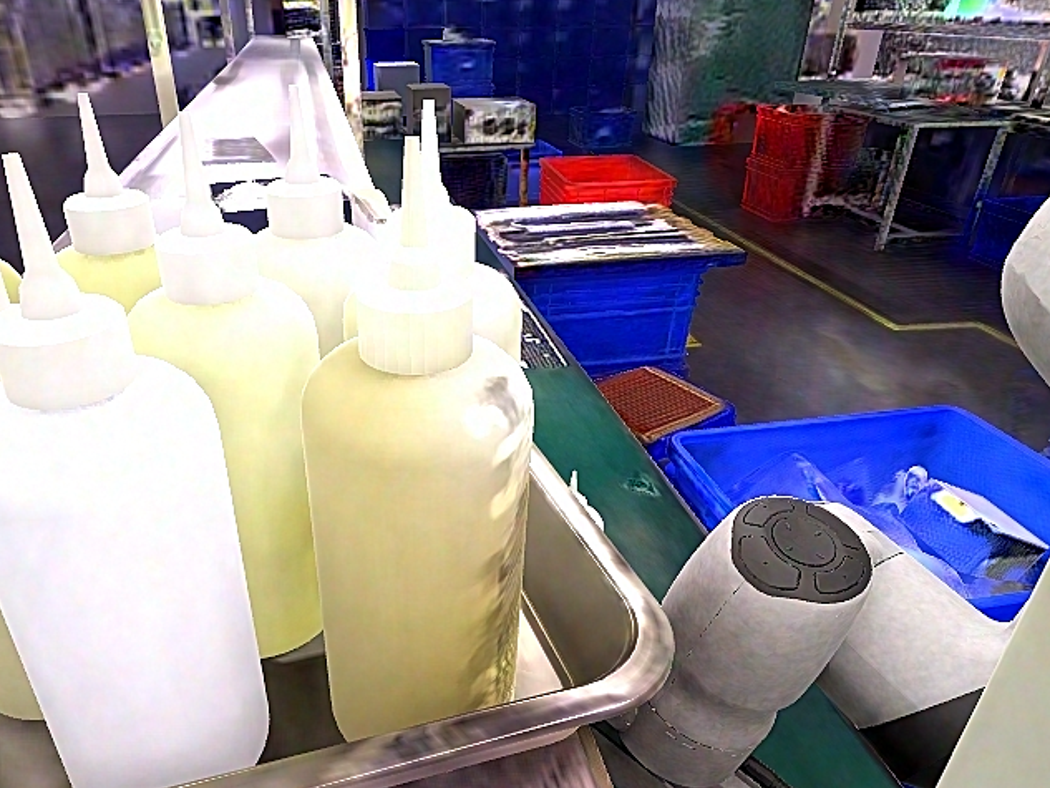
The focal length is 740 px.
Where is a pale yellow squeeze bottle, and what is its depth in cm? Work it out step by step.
Position in the image: (425, 556)
Endpoints: (313, 543), (525, 520)
Span in the image = √((525 - 313)² + (543 - 520)²) = 213 px
Physical span ≈ 6.8 cm
Distance from the camera = focal length × physical span / span in the image = 740 × 6.8 / 213 = 23.6 cm
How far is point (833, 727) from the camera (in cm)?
76.0
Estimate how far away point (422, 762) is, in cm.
22.5
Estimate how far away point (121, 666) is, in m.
0.21
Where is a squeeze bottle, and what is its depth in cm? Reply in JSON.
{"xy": [67, 457], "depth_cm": 18.5}
